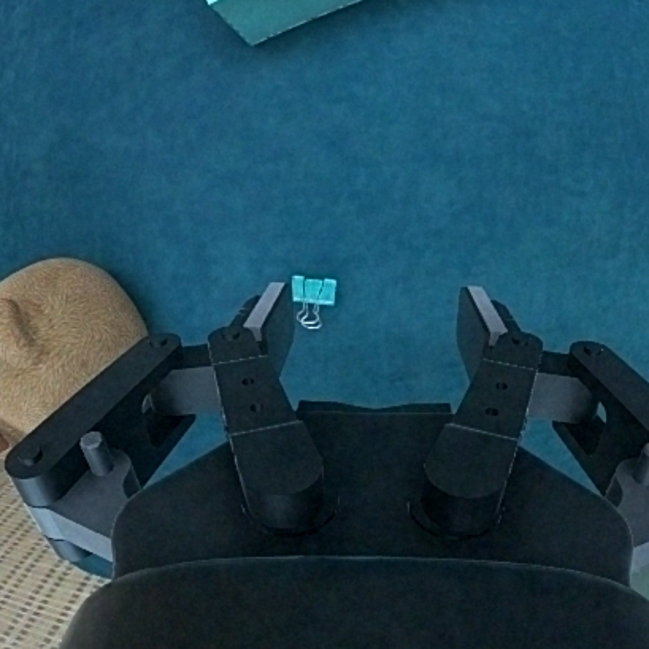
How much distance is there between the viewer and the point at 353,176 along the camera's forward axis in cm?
30.6

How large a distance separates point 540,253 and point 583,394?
0.24 metres

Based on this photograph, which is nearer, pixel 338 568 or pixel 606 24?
pixel 338 568

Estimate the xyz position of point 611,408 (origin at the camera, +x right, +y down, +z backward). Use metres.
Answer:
(0.061, 0.020, -0.084)

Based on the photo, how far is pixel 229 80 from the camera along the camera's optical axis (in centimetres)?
29.3

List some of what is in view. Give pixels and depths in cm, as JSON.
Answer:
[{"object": "teal binder clip", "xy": [313, 288], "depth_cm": 32.5}]

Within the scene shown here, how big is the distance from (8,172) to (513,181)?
1.417 feet

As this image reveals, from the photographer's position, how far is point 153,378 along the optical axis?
0.10 m

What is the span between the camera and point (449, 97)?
28.2 centimetres

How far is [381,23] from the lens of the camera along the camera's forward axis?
0.886 ft

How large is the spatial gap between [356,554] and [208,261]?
30.2 centimetres

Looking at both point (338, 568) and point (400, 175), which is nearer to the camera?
point (338, 568)

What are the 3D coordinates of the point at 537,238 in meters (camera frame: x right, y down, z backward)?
(0.157, -0.061, -0.305)

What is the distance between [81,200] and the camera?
332mm

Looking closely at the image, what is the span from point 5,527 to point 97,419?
2.621ft

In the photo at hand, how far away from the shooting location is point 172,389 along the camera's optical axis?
0.11m

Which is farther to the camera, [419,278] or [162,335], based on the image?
[419,278]

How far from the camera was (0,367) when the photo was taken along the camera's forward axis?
245mm
